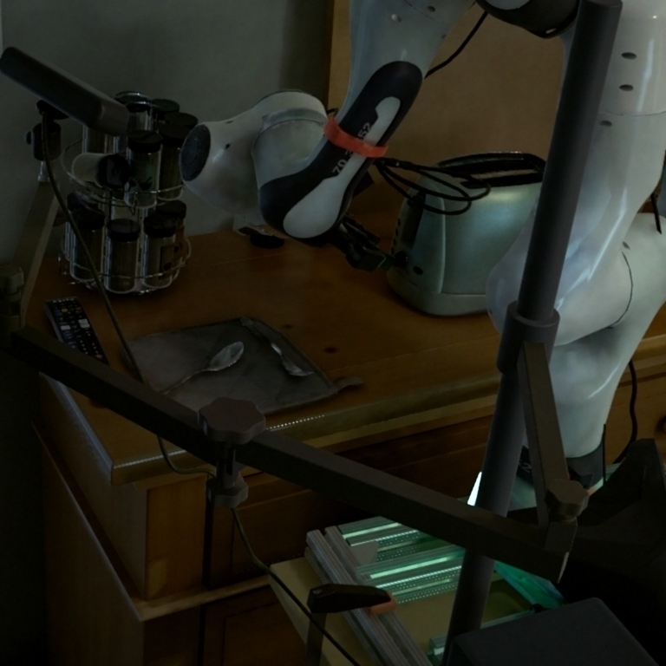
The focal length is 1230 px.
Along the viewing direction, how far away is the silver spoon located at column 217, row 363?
152 cm.
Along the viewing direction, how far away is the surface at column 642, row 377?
182 cm.
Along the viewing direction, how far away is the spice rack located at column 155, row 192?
155 cm.
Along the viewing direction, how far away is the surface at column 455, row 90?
184 cm.
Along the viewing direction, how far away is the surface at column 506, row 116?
191 cm.
